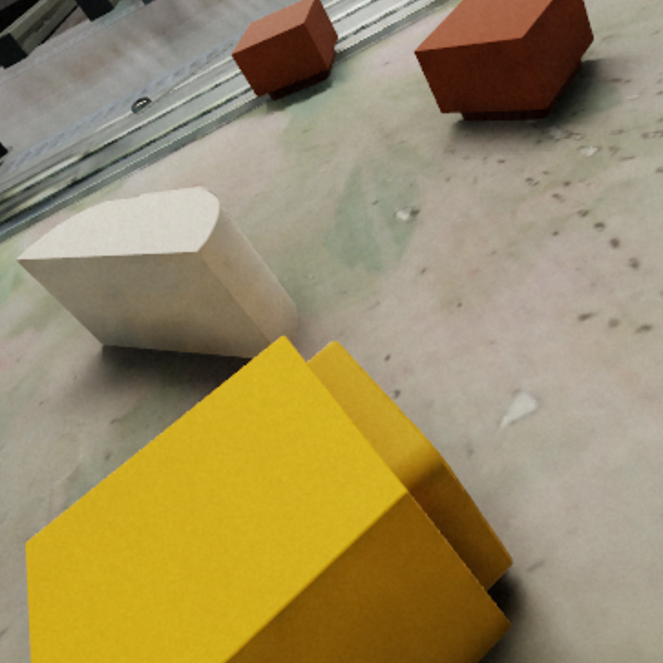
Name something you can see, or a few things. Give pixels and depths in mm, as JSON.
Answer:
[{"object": "reddish brown toy brick", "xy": [273, 48], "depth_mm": 220}, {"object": "white toy brick", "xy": [190, 263], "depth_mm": 118}, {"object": "yellow toy brick", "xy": [331, 621], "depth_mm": 66}]

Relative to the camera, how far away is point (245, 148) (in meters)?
0.220

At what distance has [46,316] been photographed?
0.201 m

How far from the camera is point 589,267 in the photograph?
110mm

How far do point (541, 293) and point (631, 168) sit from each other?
0.035m

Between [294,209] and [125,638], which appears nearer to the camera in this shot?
[125,638]

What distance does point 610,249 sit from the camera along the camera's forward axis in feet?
0.360

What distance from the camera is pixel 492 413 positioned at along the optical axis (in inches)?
3.99

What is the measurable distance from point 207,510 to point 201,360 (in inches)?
3.04

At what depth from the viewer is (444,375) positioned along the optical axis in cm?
11.1

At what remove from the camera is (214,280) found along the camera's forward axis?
0.392 feet

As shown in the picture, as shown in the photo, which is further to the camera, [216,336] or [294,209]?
[294,209]

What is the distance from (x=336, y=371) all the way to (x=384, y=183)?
92 millimetres

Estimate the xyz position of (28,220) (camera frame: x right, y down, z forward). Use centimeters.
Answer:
(-12.8, -5.1, 27.8)

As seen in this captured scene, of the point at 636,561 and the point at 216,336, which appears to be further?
the point at 216,336

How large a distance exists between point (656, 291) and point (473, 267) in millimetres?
35

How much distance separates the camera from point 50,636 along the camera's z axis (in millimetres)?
73

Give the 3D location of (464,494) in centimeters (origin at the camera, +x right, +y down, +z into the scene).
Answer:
(1.5, 1.6, 7.1)
